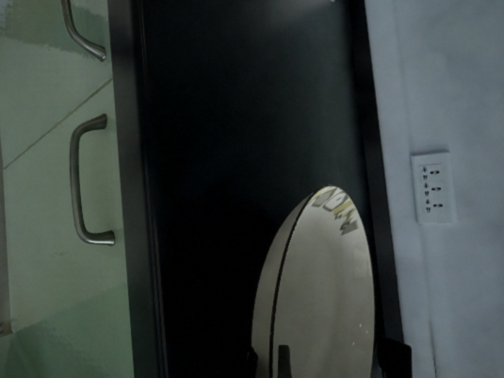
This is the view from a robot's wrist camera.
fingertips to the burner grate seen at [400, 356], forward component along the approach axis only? 31.1cm
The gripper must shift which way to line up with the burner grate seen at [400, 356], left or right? right
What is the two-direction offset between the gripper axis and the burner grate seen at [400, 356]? 22.9cm to the right / 19.2cm down
